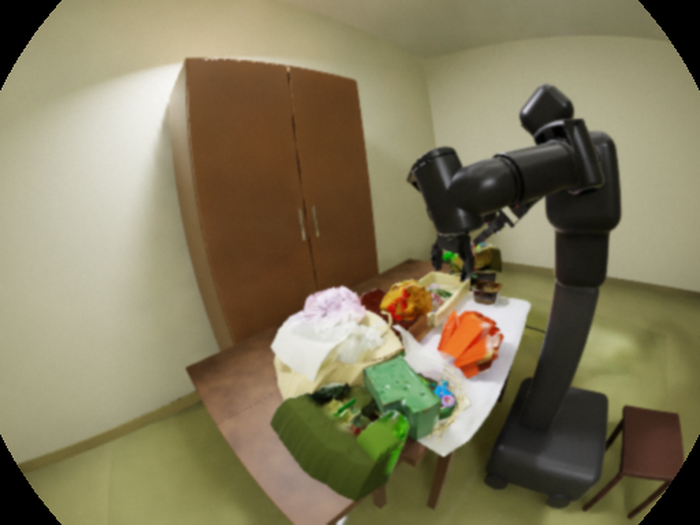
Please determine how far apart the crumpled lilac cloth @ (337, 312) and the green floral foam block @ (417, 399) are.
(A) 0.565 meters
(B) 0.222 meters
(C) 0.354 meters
(C)
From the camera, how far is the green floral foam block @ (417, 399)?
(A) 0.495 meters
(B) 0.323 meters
(A)
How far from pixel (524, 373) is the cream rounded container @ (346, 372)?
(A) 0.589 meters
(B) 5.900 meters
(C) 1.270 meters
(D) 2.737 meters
(C)
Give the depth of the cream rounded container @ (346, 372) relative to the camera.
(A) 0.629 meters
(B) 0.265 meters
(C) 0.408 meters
(A)
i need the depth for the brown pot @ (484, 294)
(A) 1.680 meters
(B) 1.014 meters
(B)
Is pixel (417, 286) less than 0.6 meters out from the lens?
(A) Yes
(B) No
(B)
